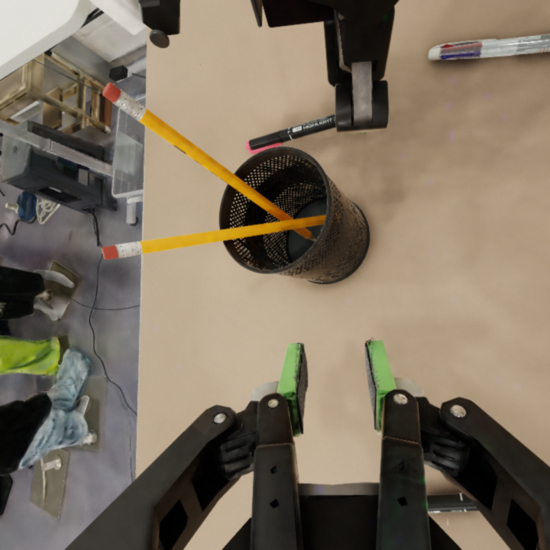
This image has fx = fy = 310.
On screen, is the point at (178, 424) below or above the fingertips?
below
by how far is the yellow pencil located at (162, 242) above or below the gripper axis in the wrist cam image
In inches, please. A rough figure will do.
2 inches up
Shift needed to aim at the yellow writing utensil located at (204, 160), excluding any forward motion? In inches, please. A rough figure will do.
3 inches left; 4 inches up
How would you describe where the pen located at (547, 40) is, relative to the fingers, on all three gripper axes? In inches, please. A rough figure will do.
6 inches right; 7 inches up; 5 inches forward
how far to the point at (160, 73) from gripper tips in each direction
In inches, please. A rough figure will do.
9 inches left; 8 inches up; 13 inches forward
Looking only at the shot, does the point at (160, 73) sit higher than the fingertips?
yes
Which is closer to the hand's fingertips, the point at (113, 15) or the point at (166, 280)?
the point at (113, 15)
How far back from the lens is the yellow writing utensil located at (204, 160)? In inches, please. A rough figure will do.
~7 inches
